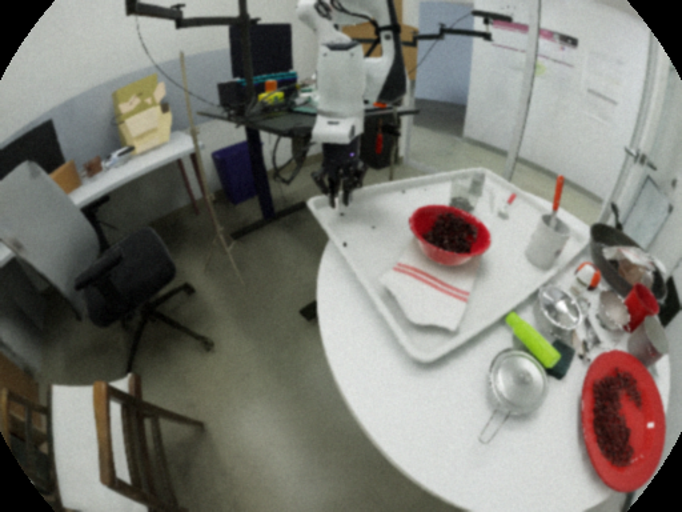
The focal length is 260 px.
From the camera, the clear container seen at <465, 196> is more distant than the green bottle seen at <541, 351> by 28.0 centimeters.
The point at <121, 67> is at a depth of 102.1 centimeters.
Along the camera's viewing axis, the red plate seen at <620, 360> is 25.2 centimeters out.
The white towel seen at <432, 299> lies at roughly 39.7 centimeters from the camera.
The segment joining the office chair seen at <143, 271> and the white towel seen at <432, 299> has a length of 106.4 centimeters.
The estimated depth of the office chair seen at <143, 271> from the camera is 87.0 centimeters.
The point at <291, 359> lies at roughly 108.8 centimeters from the camera.
